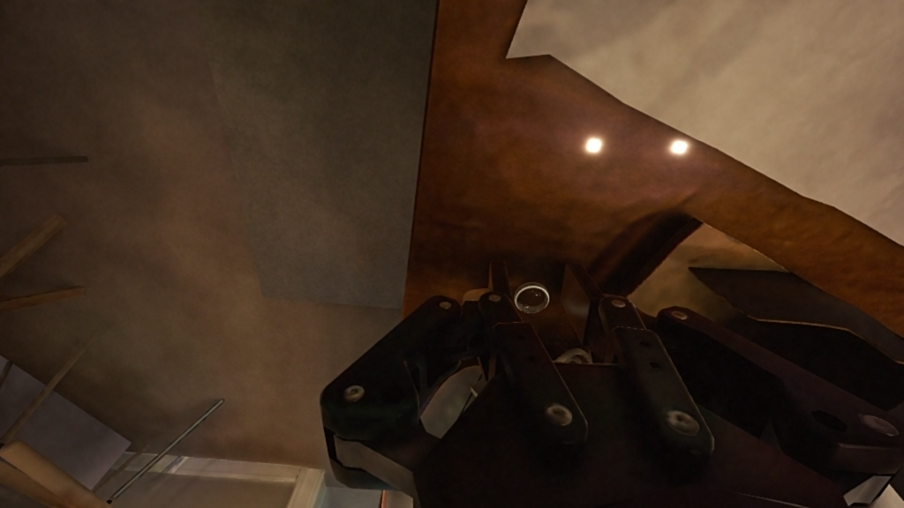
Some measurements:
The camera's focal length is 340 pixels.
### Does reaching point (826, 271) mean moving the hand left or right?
Right, that's it.

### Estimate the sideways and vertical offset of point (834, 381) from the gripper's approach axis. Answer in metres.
You'd move 0.18 metres to the right and 0.07 metres down.

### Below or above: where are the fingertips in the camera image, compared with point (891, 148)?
The fingertips appear below point (891, 148) in the camera image.

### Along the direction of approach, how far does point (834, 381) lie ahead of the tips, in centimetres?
Around 1 centimetre to go.

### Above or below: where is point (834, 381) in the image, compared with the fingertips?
Point (834, 381) appears below the fingertips in the image.

